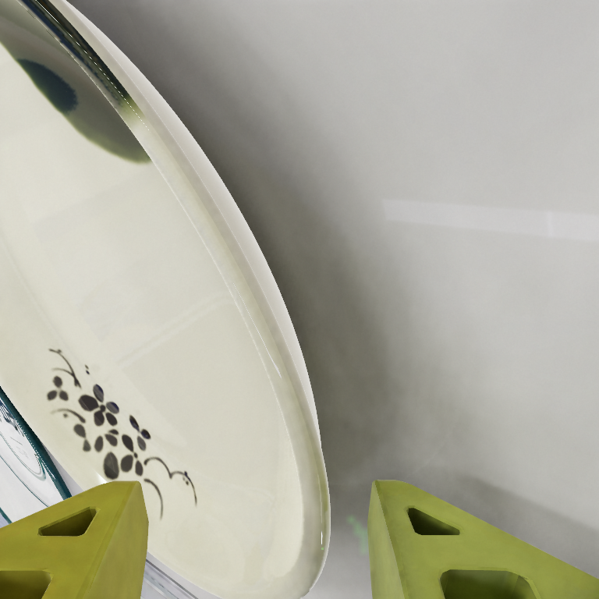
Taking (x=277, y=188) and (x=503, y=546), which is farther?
(x=277, y=188)

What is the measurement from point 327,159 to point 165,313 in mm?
60

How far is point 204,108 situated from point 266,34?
0.068ft

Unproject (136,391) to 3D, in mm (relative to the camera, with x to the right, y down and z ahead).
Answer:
(-42, 23, 177)

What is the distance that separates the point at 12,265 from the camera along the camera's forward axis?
19.2 cm

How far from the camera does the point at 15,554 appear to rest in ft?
0.275

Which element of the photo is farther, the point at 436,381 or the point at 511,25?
the point at 436,381

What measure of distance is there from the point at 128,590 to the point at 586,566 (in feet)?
0.217

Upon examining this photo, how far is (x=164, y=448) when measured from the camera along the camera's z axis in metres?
0.181

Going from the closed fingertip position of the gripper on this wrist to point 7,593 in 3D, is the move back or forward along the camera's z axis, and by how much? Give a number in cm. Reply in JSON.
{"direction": "back", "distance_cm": 2.4}

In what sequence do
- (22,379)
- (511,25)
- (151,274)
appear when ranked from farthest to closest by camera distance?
(22,379)
(151,274)
(511,25)

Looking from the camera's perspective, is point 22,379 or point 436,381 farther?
point 22,379

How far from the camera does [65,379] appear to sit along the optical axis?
0.201 meters

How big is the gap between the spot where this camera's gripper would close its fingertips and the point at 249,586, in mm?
49

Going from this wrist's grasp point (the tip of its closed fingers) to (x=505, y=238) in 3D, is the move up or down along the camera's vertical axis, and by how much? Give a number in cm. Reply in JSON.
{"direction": "up", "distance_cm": 3.7}

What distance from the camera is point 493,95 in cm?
7.5

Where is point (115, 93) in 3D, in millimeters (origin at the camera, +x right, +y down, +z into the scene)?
(-22, -25, 84)

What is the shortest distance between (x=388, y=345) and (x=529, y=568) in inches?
1.51

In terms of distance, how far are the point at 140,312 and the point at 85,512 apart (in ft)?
0.209

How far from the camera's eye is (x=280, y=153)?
103 millimetres

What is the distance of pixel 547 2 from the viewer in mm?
66

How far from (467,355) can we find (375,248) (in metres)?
0.020

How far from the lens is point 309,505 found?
10.4 cm

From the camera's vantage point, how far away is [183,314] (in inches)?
5.39

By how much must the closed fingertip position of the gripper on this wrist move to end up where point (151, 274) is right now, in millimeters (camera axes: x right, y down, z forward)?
(-23, -35, 30)

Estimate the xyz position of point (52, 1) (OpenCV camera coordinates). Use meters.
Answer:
(-0.031, -0.037, 0.086)

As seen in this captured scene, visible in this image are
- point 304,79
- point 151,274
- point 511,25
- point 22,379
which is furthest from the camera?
point 22,379
